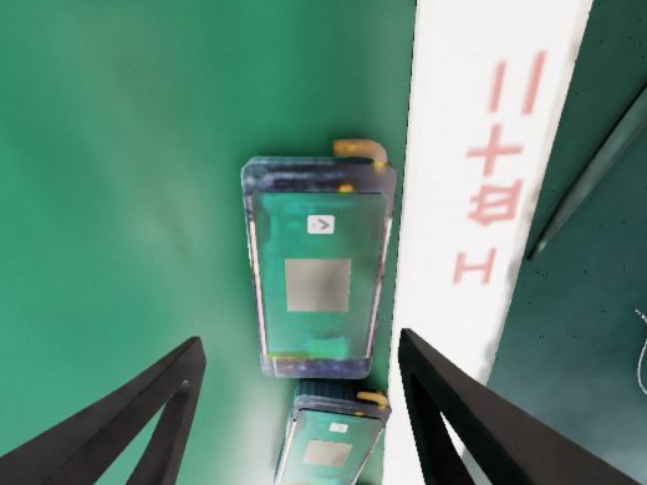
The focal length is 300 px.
The depth of the spot at pixel [504, 36] is 10 cm.
The photo places the spot at pixel [477, 218] at a depth of 13 cm.
The depth of the spot at pixel [152, 428] is 20 cm.
Looking through the camera, the spot at pixel [623, 343] is about 16 cm away.
Between the spot at pixel [19, 241] and the spot at pixel [555, 36], the more distant from the lens is the spot at pixel [19, 241].
Seen from the camera, the spot at pixel [208, 169] lies at a depth of 12 cm.
From the spot at pixel [623, 343] to the spot at pixel [19, 241] it is 30 cm.
